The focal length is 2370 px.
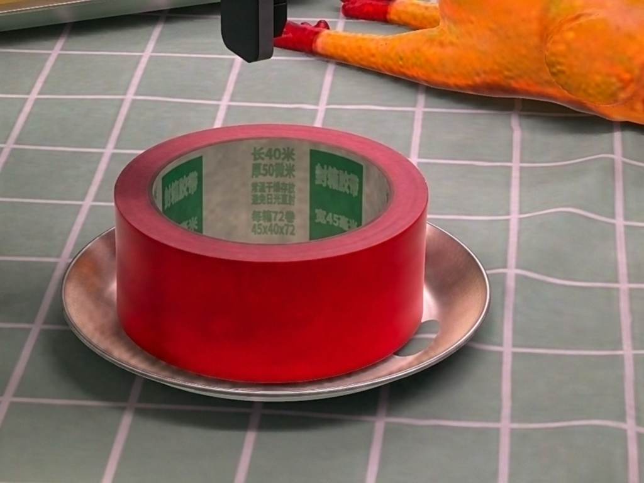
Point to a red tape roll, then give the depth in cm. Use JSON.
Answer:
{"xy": [205, 236], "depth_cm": 73.2}

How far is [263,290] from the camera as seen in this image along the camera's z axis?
2.370ft

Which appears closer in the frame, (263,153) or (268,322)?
(268,322)

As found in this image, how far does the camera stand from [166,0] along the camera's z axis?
1.032m

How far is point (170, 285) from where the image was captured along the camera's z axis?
28.87 inches

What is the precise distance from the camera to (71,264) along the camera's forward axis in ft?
2.577

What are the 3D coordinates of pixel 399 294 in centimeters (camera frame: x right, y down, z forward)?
(2.4, 1.7, 74.7)

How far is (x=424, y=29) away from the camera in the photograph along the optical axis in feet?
3.127

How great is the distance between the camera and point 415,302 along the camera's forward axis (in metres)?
0.761

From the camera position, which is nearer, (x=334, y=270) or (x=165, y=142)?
(x=334, y=270)

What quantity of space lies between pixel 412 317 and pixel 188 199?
3.50 inches

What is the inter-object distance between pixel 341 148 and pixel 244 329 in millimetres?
89

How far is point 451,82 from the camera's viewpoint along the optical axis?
940 millimetres

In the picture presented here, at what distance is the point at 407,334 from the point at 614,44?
0.626 ft

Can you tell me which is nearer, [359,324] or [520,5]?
[359,324]

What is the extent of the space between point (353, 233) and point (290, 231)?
80 mm

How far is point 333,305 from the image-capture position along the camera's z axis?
0.730 m

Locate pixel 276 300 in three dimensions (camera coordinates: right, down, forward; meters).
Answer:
(-0.014, 0.018, 0.724)
